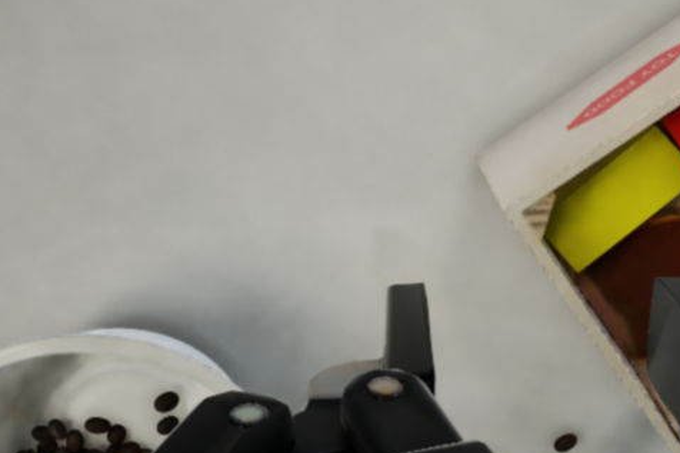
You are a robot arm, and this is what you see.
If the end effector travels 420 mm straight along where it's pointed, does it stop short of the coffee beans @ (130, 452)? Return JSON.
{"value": false}

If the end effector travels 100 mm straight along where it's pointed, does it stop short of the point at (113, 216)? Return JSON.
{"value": true}

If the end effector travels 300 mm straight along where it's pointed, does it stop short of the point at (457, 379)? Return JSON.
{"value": false}

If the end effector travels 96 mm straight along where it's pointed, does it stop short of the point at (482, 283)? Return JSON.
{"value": true}

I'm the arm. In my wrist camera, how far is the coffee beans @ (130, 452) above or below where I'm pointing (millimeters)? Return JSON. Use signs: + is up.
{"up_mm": -149}

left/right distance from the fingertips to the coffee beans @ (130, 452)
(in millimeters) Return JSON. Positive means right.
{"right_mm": -140}

